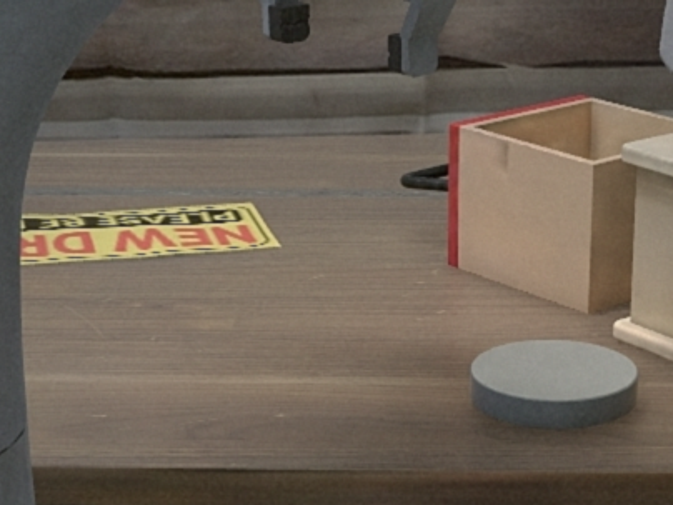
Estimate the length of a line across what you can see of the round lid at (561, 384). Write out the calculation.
Real size: about 8.5 cm
Edge pixels: (470, 384), (637, 384)
Size in pixels = 637 - 470 = 167 px
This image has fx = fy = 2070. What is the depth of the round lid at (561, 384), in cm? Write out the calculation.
Depth = focal length * real size / size in pixels = 2070 * 8.5 / 167 = 105.4 cm
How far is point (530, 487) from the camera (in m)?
0.990
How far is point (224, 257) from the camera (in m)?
1.288
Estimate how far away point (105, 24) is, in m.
1.487
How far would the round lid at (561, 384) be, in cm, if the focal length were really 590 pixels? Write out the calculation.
Depth = focal length * real size / size in pixels = 590 * 8.5 / 167 = 30.0 cm
